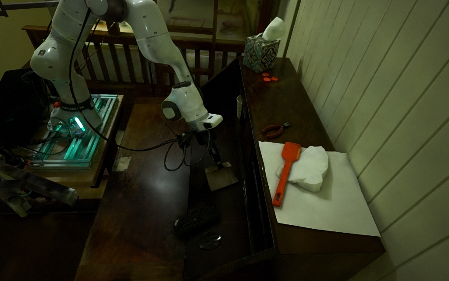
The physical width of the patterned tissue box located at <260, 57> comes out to 6.0 inches.
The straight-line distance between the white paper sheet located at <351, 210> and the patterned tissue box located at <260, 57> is 29.1 inches.
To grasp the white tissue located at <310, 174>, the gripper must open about 3.9 inches.
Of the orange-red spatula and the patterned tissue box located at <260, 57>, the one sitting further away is the patterned tissue box.
